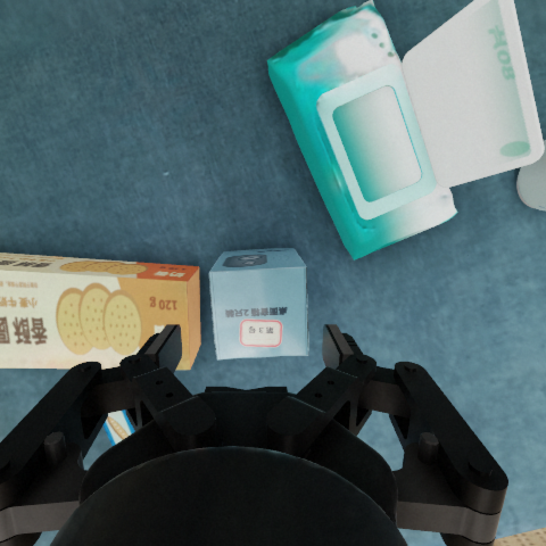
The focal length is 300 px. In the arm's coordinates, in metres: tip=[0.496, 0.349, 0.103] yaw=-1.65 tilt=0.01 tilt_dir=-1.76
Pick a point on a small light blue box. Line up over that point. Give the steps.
Small light blue box: at (272, 290)
Spot straight below the gripper: (253, 310)
Error right in the picture ≈ 0.013 m
Error up in the picture ≈ 0.016 m
Picture right, in the arm's axes = (cos(yaw), sin(yaw)) = (cos(-1.65), sin(-1.65)) = (-0.079, -0.997)
Picture up, in the arm's axes = (-sin(yaw), cos(yaw)) = (0.997, -0.079)
Move = error right × picture right + error up × picture up = 0.013 × (-0.079, -0.997) + 0.016 × (0.997, -0.079) = (0.015, -0.014) m
Target = tip + move = (0.496, 0.349) + (0.015, -0.014) = (0.511, 0.335) m
Distance to move = √(0.015² + (-0.014)²) = 0.021 m
Lined up before moving (within 0.02 m)? 0.021 ≥ 0.02, so no
